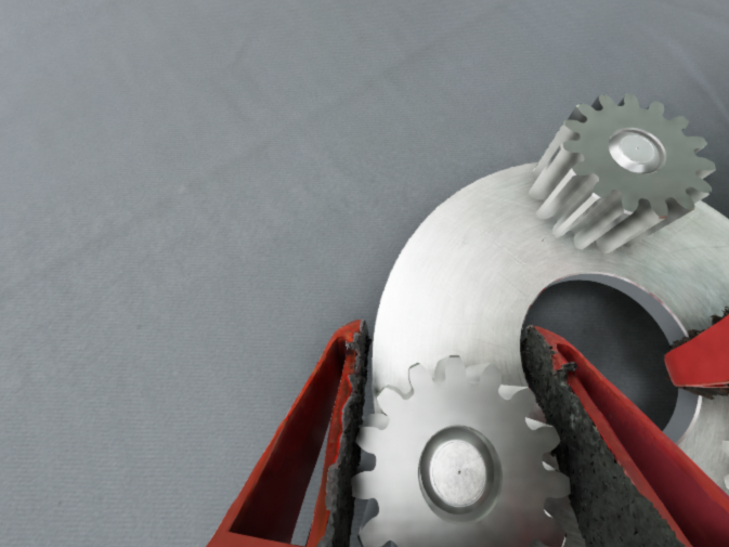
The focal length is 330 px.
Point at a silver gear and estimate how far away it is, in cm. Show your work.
Position in the image: (587, 203)
Edges: (578, 104), (653, 233)
Span in pixels = √((653 - 578)² + (233 - 104)²) = 149 px
Physical span ≈ 4.3 cm
Distance = focal length × physical span / span in pixels = 330 × 4.3 / 149 = 9.5 cm
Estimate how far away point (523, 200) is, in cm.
11.3
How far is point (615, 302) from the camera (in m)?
0.131
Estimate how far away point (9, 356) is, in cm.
11.8
